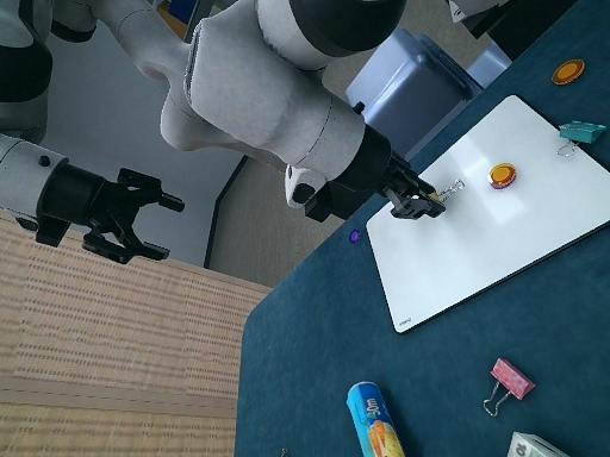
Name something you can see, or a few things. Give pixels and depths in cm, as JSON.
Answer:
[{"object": "orange disc", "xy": [502, 171], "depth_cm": 37.7}, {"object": "pink binder clip", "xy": [504, 374], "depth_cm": 30.8}, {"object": "teal binder clip", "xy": [577, 127], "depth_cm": 31.7}]

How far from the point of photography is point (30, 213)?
0.392 meters

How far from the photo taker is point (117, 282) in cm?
111.9

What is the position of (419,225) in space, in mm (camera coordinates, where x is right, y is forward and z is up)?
(175, 475, 5)

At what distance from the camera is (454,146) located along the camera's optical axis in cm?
47.1

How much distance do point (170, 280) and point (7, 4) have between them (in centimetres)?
97.8

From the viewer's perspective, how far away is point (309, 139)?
30.3 centimetres

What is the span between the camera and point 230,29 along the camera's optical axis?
26.8cm

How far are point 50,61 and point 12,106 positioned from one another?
0.236 ft

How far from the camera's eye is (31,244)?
101.9 centimetres

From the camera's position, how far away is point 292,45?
26.4 cm

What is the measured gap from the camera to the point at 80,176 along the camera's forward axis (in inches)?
15.96

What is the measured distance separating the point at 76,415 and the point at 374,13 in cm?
125.0

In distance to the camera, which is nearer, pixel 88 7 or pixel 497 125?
pixel 497 125

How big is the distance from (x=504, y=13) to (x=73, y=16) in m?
0.800

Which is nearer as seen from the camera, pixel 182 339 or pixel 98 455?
pixel 98 455

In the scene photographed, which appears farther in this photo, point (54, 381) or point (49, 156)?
point (54, 381)

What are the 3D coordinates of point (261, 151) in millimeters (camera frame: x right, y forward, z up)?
(-99, 711, 176)
